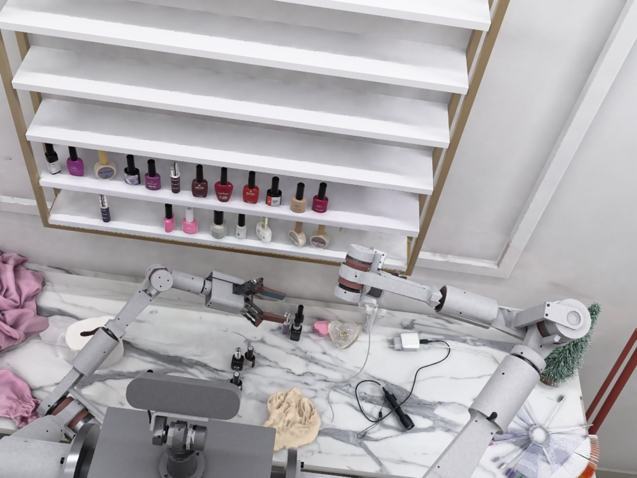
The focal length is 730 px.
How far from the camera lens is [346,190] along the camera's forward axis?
1615 mm

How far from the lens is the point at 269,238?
5.412 feet

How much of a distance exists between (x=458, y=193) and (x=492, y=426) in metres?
0.612

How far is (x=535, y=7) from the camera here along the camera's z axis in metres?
1.257

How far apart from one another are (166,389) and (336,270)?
3.053ft

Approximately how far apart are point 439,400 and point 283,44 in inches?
41.44

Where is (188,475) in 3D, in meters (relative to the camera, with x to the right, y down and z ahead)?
(-0.192, 0.351, 1.083)

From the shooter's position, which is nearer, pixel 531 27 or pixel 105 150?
pixel 531 27

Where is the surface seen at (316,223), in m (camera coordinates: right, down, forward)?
(-0.005, -0.034, 1.568)

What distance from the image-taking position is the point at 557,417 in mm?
1910

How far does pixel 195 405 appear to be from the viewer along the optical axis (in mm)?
992

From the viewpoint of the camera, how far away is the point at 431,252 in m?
1.792

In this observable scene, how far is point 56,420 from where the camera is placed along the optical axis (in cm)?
146.4

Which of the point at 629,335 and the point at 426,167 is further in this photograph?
the point at 629,335

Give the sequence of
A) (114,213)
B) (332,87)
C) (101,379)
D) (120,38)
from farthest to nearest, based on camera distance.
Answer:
(101,379) → (114,213) → (332,87) → (120,38)

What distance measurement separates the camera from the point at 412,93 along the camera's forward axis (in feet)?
4.662

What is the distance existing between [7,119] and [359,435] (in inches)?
43.25

